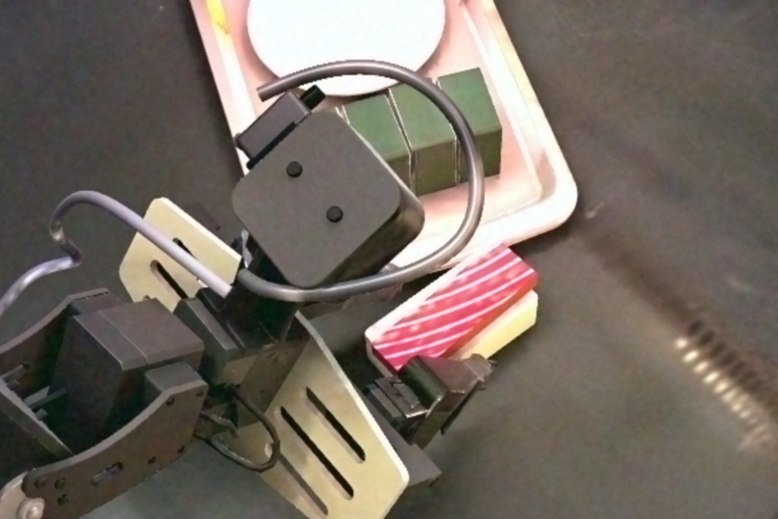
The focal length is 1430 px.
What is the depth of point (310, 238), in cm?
45.1
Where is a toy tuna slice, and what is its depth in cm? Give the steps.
Location: (437, 321)
Edges: (387, 368), (522, 260)
Size in the image = sqrt((522 - 387)**2 + (368 - 260)**2) = 173 px
Real size ~ 7.7 cm
Depth = focal length * real size / size in the image = 1430 * 7.7 / 173 = 63.6 cm
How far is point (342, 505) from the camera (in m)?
0.50
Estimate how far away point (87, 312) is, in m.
0.46
